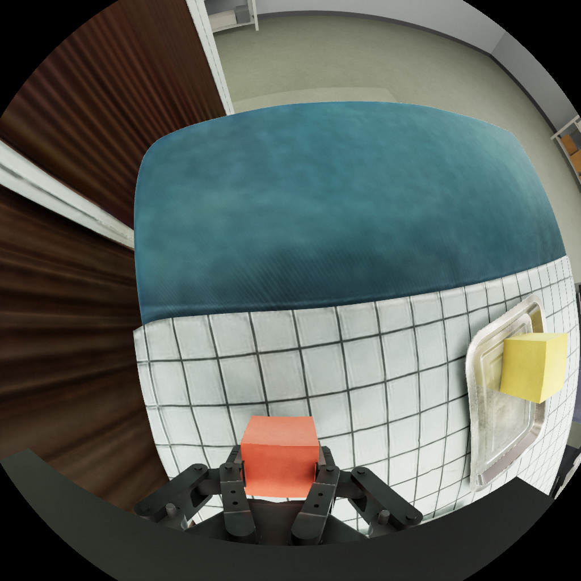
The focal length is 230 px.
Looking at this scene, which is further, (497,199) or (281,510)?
(497,199)

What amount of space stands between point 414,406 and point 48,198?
0.51 meters

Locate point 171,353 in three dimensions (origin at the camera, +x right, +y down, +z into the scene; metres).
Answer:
(-0.117, 0.062, 0.202)

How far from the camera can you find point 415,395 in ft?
0.65

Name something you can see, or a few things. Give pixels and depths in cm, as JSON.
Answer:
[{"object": "yellow block", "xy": [530, 366], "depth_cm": 14.6}, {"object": "tray", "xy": [495, 421], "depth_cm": 18.5}, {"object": "red-orange block", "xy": [277, 464], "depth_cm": 12.1}]

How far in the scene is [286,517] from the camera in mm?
71

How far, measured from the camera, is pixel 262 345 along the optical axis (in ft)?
0.67

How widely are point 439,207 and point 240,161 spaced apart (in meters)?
0.24

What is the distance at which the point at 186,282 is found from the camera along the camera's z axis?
216 mm

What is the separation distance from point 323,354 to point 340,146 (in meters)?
0.23

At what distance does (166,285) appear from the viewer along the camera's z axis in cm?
21.6

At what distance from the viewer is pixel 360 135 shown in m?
0.23

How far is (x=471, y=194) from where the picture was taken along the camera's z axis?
22.5 centimetres

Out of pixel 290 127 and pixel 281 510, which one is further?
pixel 290 127

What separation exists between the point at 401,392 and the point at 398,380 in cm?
1.4

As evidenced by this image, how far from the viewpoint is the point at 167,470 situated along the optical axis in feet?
0.59

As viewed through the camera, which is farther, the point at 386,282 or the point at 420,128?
the point at 420,128

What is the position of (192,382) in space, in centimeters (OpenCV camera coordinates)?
(-9.6, 8.9, 20.0)
